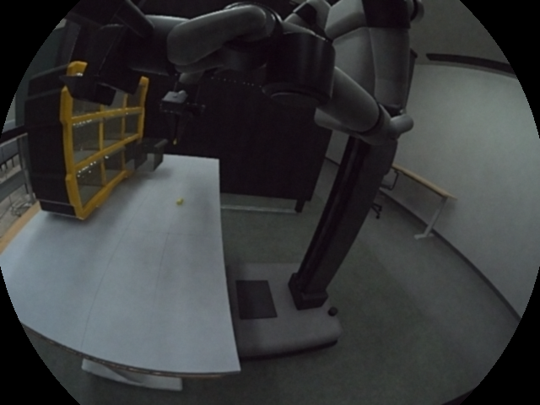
Q: Along the viewing direction, how far away is the spot at (355, 241), in cm? A rough figure will do.
A: Depth: 167 cm.
Q: Depth of the spot at (235, 395) from the viewer, in cm? A rough figure will do.
A: Depth: 45 cm.
Q: Depth reading at the spot at (187, 77), in cm? A rough figure will do.
A: Depth: 31 cm.
Q: Give me the depth of the spot at (63, 249). (in cm) A rough figure will do.
A: The spot at (63, 249) sits about 19 cm away.
Q: please estimate depth for the spot at (348, 364)
(in cm) A rough figure will do.
A: I'd estimate 63 cm.
Q: Any idea how far the spot at (356, 383) is from the spot at (235, 395), in cm? A rough figure will do.
A: About 54 cm.
Q: Is the spot at (222, 96) farther from the camera than the spot at (356, 383), or is it the other way around?
A: The spot at (222, 96) is farther.
